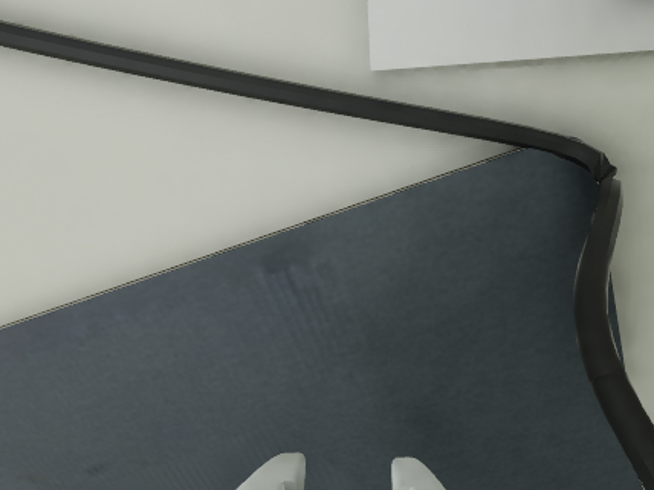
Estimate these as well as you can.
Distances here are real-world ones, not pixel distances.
Report the point-to-point distance between the point at (202, 49) and the point at (469, 357). Answer in a sentence.
Taking depth into account, the point at (202, 49) and the point at (469, 357) are 9.3 cm apart.
Q: distance between the point at (278, 135) and the point at (546, 156)? Answer in a sentence.
Taking depth into account, the point at (278, 135) and the point at (546, 156) are 5.8 cm apart.
How far back from the lens is the point at (301, 188)? Answer in a sentence.
The camera is separated from the point at (301, 188) by 9.5 cm.
For this image, determine the depth of the point at (469, 357). Answer in a sentence.
The point at (469, 357) sits 10.3 cm from the camera.
Depth of the point at (202, 49) from the viewer? Answer in a sentence.
In camera coordinates, the point at (202, 49) has a depth of 8.6 cm.
The point at (367, 240) is how far from the camera? Answer in a sentence.
The camera is separated from the point at (367, 240) by 9.4 cm.
What distance is the point at (546, 156) from the camera at? Answer in a sentence.
Looking through the camera, the point at (546, 156) is about 8.4 cm away.
